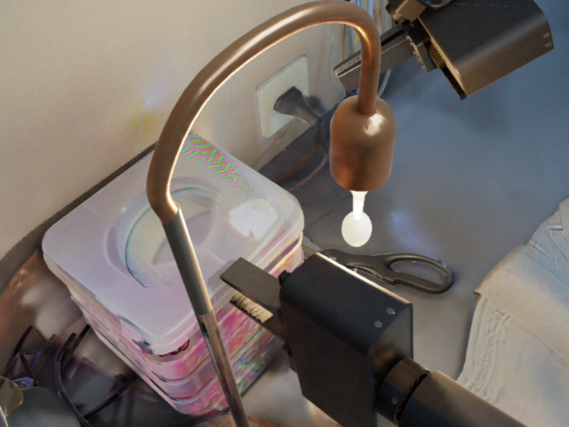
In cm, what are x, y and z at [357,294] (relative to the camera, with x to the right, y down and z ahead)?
(4.5, 5.0, 43.5)

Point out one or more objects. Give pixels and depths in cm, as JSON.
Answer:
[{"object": "black handled scissors", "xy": [380, 267], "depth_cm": 71.1}, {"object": "wall outlet", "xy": [286, 80], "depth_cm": 73.5}, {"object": "dark grey plug", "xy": [300, 109], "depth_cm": 73.7}, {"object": "copper desk lamp", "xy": [366, 171], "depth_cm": 41.4}]

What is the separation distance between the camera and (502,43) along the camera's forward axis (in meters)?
0.53

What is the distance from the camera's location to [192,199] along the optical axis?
0.59 meters

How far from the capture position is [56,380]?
0.65 m

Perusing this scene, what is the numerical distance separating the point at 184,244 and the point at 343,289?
134mm

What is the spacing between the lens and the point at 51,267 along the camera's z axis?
1.872 feet

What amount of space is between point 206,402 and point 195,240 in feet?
0.54

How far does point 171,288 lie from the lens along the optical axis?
0.54m

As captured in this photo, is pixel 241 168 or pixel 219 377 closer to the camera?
pixel 219 377

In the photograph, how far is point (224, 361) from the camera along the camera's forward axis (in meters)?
0.45

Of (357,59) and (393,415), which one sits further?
(357,59)

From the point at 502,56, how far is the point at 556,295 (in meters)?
0.24

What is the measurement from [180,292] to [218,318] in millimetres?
81

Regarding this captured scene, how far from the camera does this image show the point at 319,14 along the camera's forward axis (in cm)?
31.0

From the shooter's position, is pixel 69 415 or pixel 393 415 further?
pixel 69 415

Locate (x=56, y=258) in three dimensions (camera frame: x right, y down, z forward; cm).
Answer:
(-18.1, 3.6, 56.0)

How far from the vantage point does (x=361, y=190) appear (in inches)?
16.88
